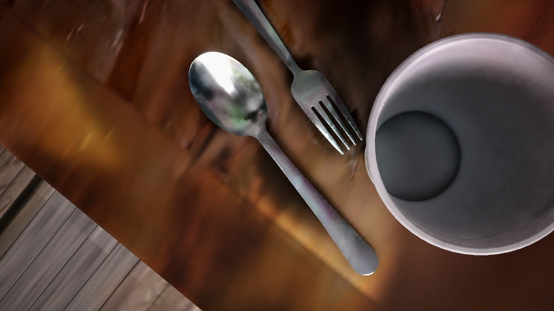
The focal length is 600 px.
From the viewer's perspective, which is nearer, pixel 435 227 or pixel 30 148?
pixel 435 227

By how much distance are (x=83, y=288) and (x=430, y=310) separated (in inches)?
37.44

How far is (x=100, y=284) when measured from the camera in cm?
122.1

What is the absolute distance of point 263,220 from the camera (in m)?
0.448

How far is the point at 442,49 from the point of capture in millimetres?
250

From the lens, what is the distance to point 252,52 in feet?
1.485

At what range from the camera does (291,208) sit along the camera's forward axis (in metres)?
0.447

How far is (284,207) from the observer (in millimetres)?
447

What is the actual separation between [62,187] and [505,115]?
32.6cm

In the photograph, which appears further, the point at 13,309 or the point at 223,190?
the point at 13,309

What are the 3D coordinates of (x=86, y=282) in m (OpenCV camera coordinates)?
(-0.390, 0.260, 1.224)

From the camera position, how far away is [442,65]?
28.3cm

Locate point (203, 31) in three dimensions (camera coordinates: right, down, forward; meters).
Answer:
(-0.056, -0.095, 0.456)

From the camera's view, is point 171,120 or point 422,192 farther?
point 171,120

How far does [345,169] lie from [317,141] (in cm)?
3.0

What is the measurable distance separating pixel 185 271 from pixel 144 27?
19.1 centimetres

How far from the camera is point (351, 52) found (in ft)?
1.465

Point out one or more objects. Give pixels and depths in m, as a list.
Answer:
- utensil [310, 88]: 0.433 m
- spoon [235, 110]: 0.448 m
- tall gray cup [485, 133]: 0.357 m
